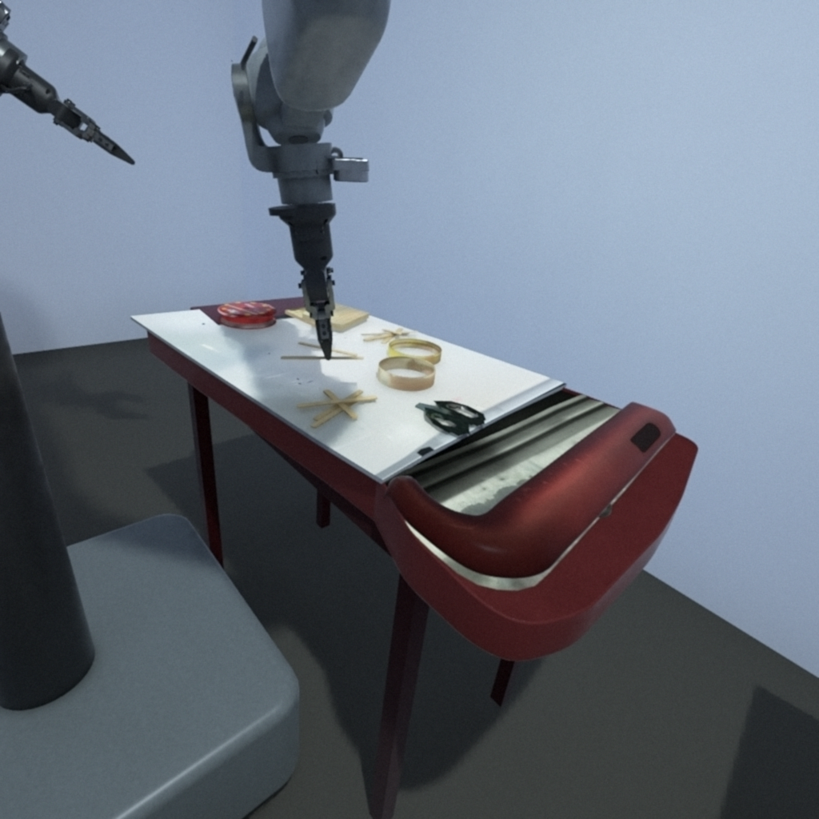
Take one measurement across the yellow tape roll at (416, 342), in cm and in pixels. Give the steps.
Actual span: about 9.8 cm
Opposite edges: (388, 345), (441, 354)
Span in the image = sqrt((441 - 388)^2 + (354 - 345)^2) = 54 px
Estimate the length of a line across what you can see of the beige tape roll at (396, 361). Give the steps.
Actual span: about 8.9 cm
Opposite edges: (377, 373), (435, 373)
Span in the image = 435 - 377 = 58 px
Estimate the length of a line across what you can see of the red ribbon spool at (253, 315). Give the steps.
Actual span: about 9.3 cm
Opposite edges: (222, 315), (273, 315)
Span in the image = 273 - 222 = 51 px
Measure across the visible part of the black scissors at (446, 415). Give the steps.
Actual span: about 9.5 cm
Opposite edges: (415, 407), (479, 425)
Span in the image = sqrt((479 - 415)^2 + (425 - 407)^2) = 66 px
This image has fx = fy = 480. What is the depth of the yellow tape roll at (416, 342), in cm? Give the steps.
Depth = focal length * actual span / span in the image = 480 * 9.8 / 54 = 87.1 cm
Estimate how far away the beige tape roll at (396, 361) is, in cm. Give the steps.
Depth = focal length * actual span / span in the image = 480 * 8.9 / 58 = 73.7 cm
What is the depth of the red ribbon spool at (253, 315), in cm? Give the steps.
Depth = focal length * actual span / span in the image = 480 * 9.3 / 51 = 87.5 cm
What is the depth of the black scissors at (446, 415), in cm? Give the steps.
Depth = focal length * actual span / span in the image = 480 * 9.5 / 66 = 69.1 cm
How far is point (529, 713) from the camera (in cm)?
101.5
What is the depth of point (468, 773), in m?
0.901
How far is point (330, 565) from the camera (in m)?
1.328
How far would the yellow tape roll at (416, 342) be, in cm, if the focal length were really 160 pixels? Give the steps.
Depth = focal length * actual span / span in the image = 160 * 9.8 / 54 = 29.0 cm
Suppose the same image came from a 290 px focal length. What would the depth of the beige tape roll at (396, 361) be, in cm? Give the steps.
Depth = focal length * actual span / span in the image = 290 * 8.9 / 58 = 44.5 cm
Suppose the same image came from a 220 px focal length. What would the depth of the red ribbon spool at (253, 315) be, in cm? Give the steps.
Depth = focal length * actual span / span in the image = 220 * 9.3 / 51 = 40.1 cm
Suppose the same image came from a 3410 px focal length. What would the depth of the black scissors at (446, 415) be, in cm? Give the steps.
Depth = focal length * actual span / span in the image = 3410 * 9.5 / 66 = 490.8 cm
